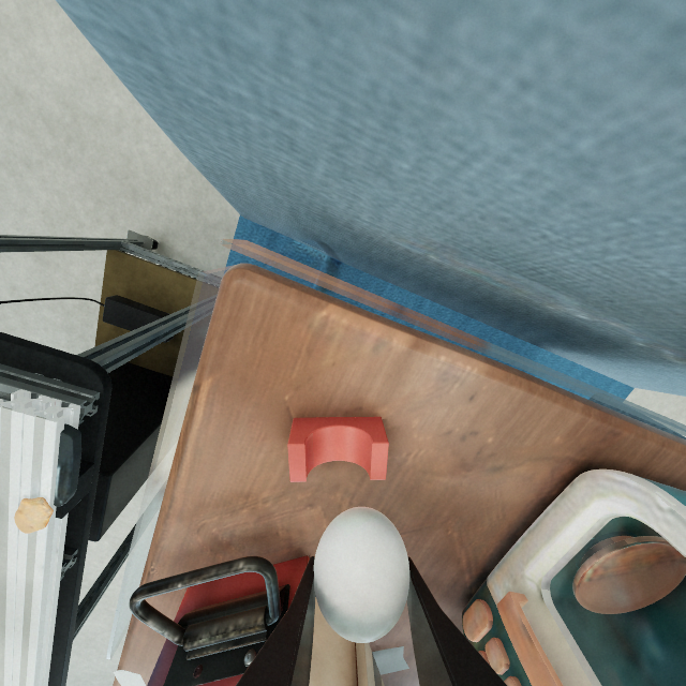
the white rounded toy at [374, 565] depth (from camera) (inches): 4.2
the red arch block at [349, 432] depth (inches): 7.1
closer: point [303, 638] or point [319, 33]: point [319, 33]
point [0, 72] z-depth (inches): 24.6
